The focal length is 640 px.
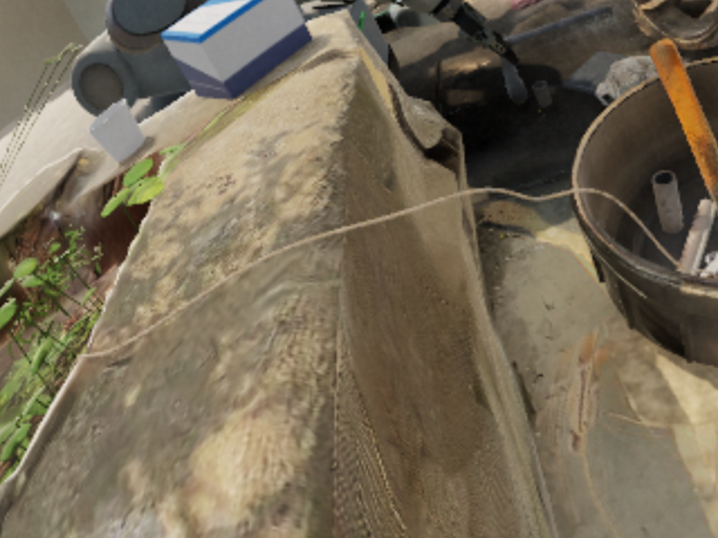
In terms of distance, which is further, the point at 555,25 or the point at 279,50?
the point at 555,25

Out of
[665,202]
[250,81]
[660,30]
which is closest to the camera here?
[250,81]

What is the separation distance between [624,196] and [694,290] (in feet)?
0.888

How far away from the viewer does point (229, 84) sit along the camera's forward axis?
585mm

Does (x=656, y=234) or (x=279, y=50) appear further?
(x=656, y=234)

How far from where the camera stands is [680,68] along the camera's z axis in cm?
60.6

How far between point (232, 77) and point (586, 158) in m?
0.365

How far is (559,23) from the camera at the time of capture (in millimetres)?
1250

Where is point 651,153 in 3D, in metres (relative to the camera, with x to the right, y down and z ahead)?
(0.347, -0.137, 0.697)

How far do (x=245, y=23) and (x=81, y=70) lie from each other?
0.757m

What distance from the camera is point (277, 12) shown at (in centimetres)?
58.6

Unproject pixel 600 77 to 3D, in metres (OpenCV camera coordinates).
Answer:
(0.424, -0.345, 1.052)

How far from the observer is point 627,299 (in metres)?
0.556

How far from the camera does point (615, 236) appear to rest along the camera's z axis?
2.184ft

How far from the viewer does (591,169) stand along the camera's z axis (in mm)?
630

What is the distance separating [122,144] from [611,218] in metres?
0.539

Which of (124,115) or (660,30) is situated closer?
(124,115)

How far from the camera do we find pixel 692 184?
0.696 m

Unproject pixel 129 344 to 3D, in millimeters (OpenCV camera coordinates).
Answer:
(-130, 43, 344)

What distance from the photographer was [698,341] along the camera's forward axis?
19.85 inches

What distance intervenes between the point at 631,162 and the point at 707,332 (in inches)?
10.80

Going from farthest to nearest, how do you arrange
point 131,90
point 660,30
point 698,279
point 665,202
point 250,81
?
point 131,90 > point 660,30 > point 665,202 > point 250,81 > point 698,279

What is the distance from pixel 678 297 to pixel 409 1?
65.1 cm
